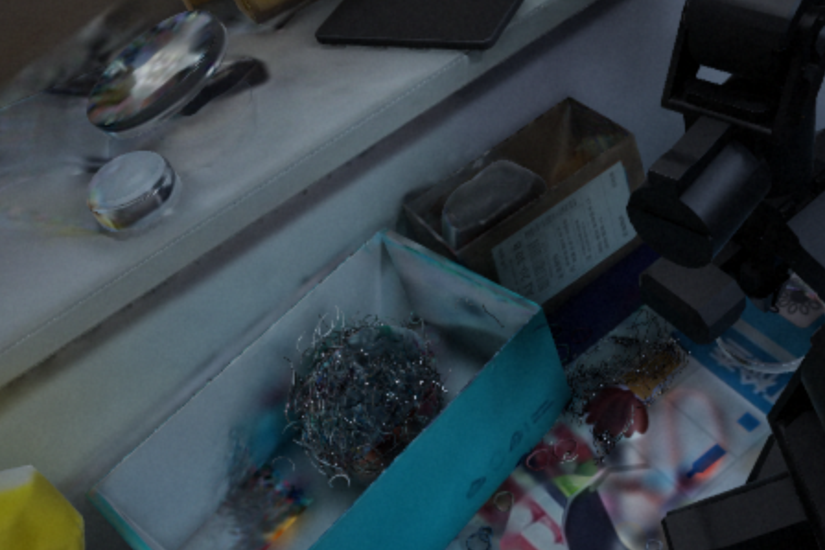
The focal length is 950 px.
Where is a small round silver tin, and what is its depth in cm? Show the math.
Position in the image: (148, 194)
Edge pixels: (93, 216), (170, 165)
Apparent size = sqrt((170 - 93)**2 + (216 - 165)**2) = 92 px
Physical size ~ 6.0 cm
Distance = focal length * physical size / apparent size = 950 * 6.0 / 92 = 62.0 cm
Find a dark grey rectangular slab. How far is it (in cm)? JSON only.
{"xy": [365, 24], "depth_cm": 75.3}
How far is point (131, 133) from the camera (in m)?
0.671
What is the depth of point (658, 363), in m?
0.709
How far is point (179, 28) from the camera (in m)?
0.716
